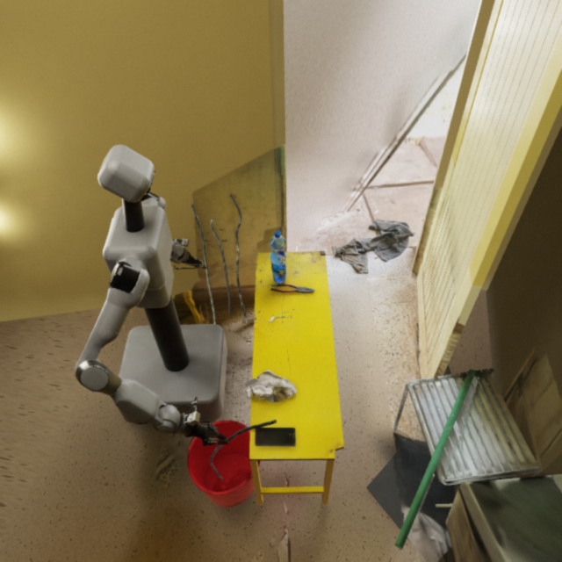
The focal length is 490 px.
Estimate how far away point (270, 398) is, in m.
2.00
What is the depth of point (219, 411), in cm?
244.7
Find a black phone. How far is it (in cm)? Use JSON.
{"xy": [278, 435], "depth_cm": 190.6}
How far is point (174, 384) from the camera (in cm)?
240.3
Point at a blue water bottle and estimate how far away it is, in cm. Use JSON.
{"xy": [280, 268], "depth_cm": 235.8}
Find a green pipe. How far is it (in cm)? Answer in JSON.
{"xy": [413, 512], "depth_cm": 175.2}
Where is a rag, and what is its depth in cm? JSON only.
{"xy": [268, 390], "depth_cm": 198.6}
